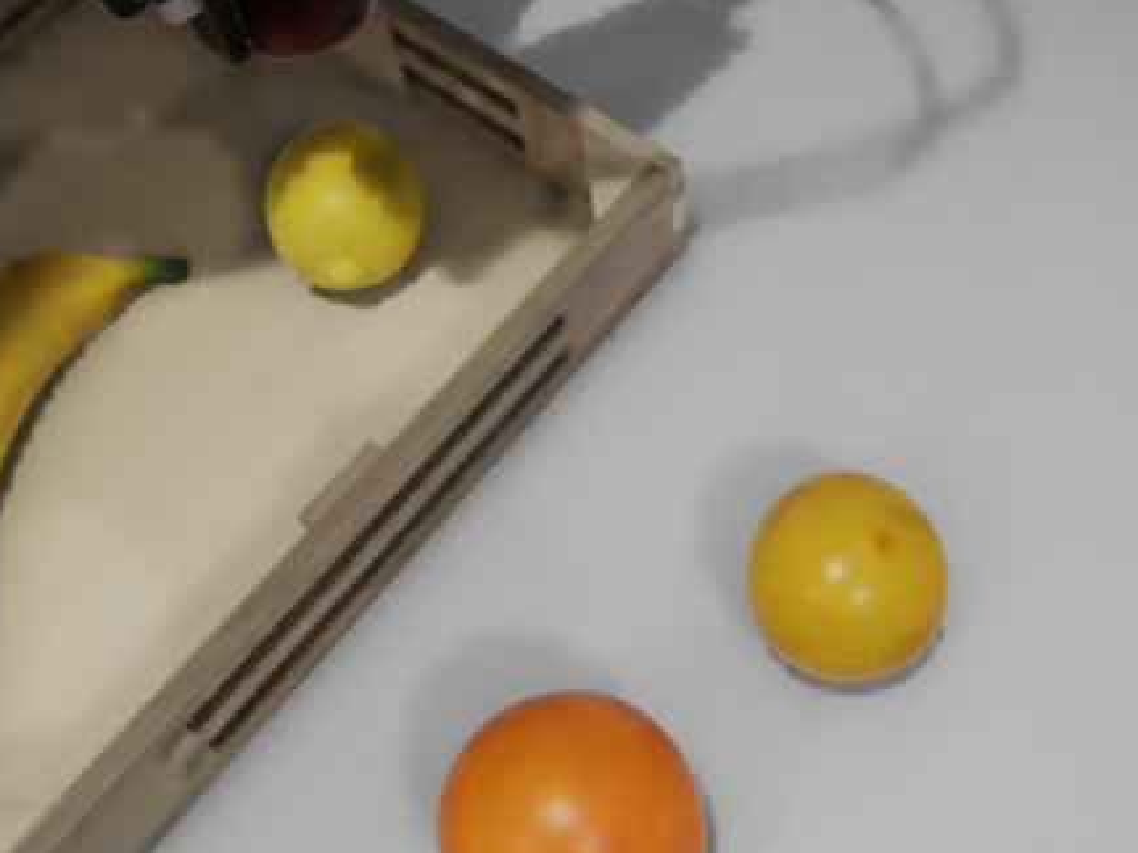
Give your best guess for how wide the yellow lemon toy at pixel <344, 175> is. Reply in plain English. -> The physical width of the yellow lemon toy at pixel <344, 175> comes out to 5.2 cm.
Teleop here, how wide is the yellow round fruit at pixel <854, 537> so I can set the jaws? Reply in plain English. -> The yellow round fruit at pixel <854, 537> measures 5.8 cm across.
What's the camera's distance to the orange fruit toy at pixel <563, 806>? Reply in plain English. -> The image puts the orange fruit toy at pixel <563, 806> at a depth of 37.4 cm.
